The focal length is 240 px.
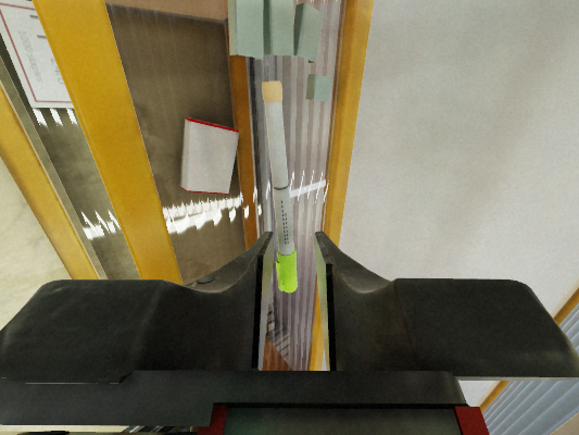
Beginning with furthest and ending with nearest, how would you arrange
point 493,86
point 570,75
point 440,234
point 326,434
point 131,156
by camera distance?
point 440,234 > point 493,86 > point 570,75 > point 131,156 > point 326,434

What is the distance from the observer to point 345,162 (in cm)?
16.9

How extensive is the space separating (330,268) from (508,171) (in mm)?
151

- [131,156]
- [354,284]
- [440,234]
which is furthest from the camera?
[440,234]

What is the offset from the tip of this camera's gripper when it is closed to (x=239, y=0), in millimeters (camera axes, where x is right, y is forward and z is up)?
(-22, -53, 88)

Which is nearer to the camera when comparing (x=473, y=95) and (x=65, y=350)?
(x=65, y=350)

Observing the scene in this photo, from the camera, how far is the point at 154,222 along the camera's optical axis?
0.105 meters

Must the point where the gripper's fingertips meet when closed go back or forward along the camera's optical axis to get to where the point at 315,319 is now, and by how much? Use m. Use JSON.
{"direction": "forward", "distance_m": 0.104}

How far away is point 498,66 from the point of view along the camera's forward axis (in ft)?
0.472

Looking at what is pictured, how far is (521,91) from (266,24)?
0.499ft

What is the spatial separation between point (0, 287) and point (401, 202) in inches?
14.03

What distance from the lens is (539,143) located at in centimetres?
14.0

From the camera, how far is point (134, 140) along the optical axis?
0.089 meters

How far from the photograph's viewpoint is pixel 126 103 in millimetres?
83

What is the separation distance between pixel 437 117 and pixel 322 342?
245mm

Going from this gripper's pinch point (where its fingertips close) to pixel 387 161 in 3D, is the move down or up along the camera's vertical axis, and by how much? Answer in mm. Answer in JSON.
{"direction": "up", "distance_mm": 59}

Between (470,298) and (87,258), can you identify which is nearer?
(470,298)

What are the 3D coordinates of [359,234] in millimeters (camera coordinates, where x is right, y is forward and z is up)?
(82, 280, -20)

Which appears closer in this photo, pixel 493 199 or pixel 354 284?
pixel 354 284

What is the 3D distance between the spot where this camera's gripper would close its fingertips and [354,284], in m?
0.077

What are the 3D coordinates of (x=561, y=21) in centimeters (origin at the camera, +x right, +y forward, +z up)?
(14.0, 12.0, 10.1)

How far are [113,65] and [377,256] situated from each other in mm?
261

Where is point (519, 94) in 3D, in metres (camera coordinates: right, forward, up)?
(0.138, 0.140, 0.073)

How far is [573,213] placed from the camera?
138 millimetres

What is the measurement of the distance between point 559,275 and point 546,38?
14.0 cm

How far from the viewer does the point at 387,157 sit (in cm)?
22.1

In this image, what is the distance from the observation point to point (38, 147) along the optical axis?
0.189 meters
